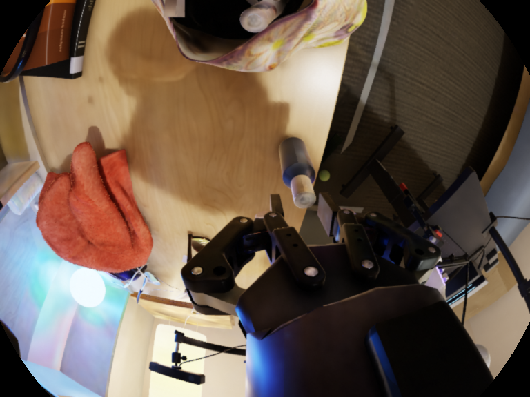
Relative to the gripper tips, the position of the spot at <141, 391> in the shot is lower.
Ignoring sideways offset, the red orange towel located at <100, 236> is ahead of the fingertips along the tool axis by 0.05 m.
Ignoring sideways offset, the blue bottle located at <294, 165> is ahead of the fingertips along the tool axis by 0.04 m.
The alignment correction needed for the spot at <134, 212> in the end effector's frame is 0.26 m left and 0.07 m down.
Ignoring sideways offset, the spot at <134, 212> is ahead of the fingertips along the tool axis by 0.12 m.
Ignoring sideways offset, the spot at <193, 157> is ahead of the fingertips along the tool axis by 0.11 m.
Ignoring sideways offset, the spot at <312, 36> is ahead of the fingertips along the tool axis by 0.01 m.
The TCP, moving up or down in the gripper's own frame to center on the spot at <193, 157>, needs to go 0.02 m up.
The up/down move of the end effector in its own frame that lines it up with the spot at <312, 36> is 0.15 m up.
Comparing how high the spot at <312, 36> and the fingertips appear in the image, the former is higher.
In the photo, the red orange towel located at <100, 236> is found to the left of the gripper.
